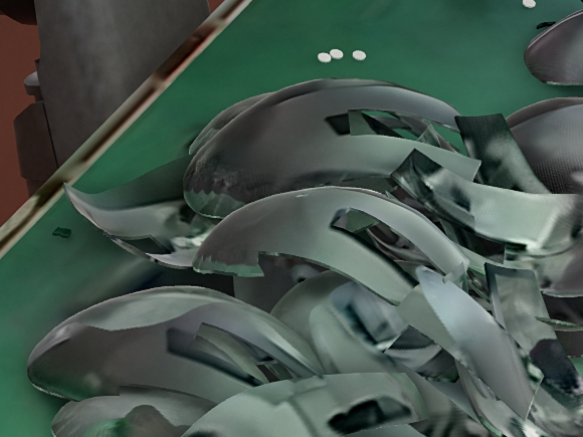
Q: dist the point at (218, 189) to the grey mouse shell at (574, 48), in m? A rough figure will do.
A: 0.2 meters
Q: From where this photo was taken, how far away is the grey mouse shell at (574, 48), in m? A rough figure will do.
A: 1.4 meters
Q: I need to know: is the point at (349, 375) over 2 meters from the camera? (yes/no)
A: no
Q: i need the depth for the point at (562, 398)
Report lengths in m. A rough figure will do.
A: 1.2 meters
Q: Compare the point at (122, 38) with the point at (173, 258): which one is closer to the camera?
A: the point at (173, 258)
Q: The point at (543, 275) — depth, in m? A rough figure will do.
A: 1.3 meters
Q: Straight-line distance, the point at (173, 258) to the point at (122, 38), in m? A rough figure will do.
A: 0.3 meters
